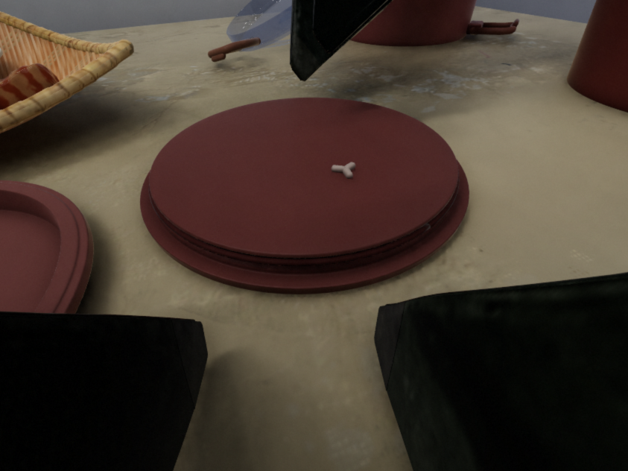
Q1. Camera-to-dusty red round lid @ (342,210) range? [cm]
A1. 11.0

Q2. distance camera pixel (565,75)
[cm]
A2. 25.0

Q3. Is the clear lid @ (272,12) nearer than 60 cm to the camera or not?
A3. Yes

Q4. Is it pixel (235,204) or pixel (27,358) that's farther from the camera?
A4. pixel (235,204)

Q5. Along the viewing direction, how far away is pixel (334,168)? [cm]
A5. 12.7

